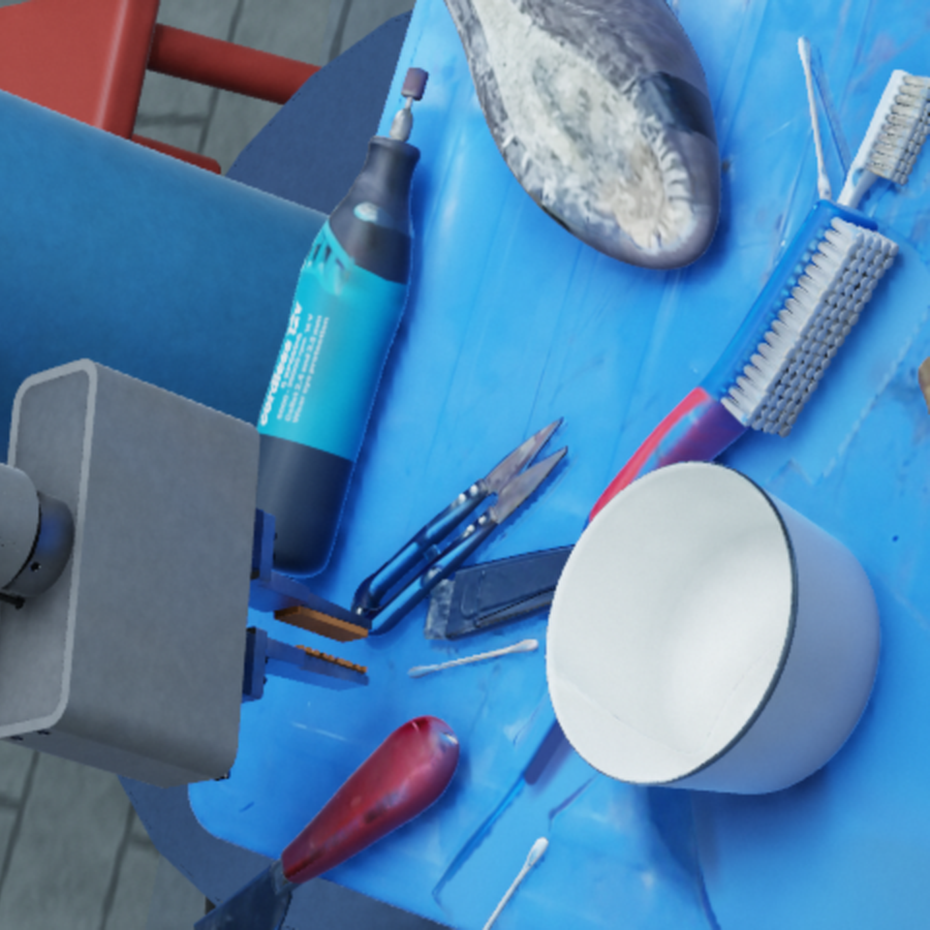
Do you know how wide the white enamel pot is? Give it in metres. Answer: 0.12 m
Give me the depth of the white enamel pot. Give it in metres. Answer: 1.19 m
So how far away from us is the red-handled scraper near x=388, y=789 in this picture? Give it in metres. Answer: 1.28 m
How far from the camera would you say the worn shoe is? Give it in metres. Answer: 1.27 m
